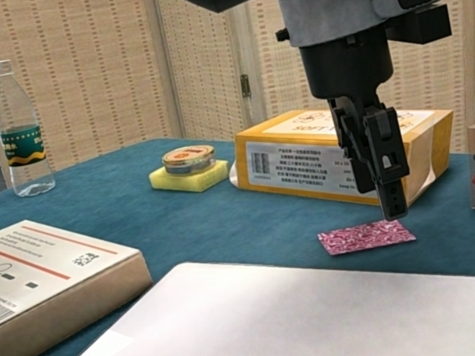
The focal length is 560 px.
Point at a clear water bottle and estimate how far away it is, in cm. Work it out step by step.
Position in the image: (8, 120)
Endpoints: (2, 72), (36, 194)
Apparent span = √((36 - 2)² + (194 - 72)²) = 127 px
True span ≈ 18.8 cm
Depth = focal length × true span / apparent span = 560 × 18.8 / 127 = 82.9 cm
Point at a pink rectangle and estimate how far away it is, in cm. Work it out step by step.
Position in the image: (362, 232)
Endpoints: (323, 244), (405, 228)
Apparent span = √((405 - 323)² + (244 - 228)²) = 84 px
True span ≈ 8.4 cm
Depth = focal length × true span / apparent span = 560 × 8.4 / 84 = 56.0 cm
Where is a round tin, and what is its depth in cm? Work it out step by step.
Position in the image: (197, 167)
Endpoints: (166, 171), (215, 161)
Apparent span = √((215 - 166)² + (171 - 161)²) = 50 px
True span ≈ 7.3 cm
Depth = focal length × true span / apparent span = 560 × 7.3 / 50 = 81.8 cm
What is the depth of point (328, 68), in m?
0.460
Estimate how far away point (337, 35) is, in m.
0.439
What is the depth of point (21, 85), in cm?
141.8
